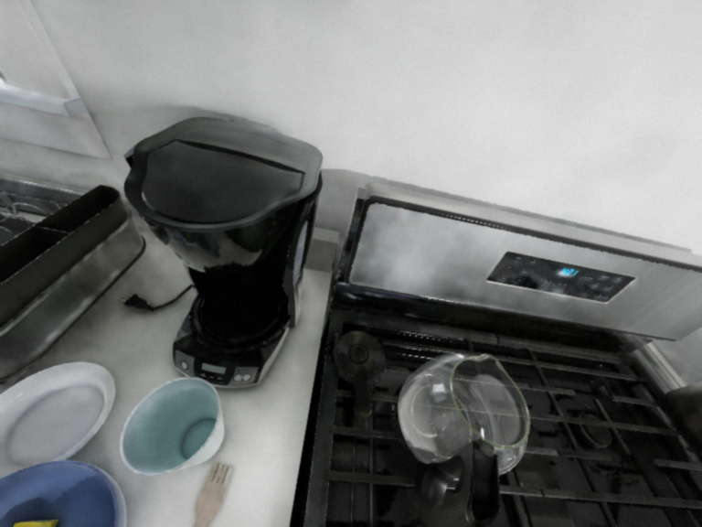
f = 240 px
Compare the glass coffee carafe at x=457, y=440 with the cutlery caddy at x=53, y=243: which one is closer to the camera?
the glass coffee carafe
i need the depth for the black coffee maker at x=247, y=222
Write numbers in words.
two hundred twenty-five millimetres
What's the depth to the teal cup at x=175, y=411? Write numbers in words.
three hundred seven millimetres
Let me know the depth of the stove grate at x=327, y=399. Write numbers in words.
three hundred eighty-two millimetres
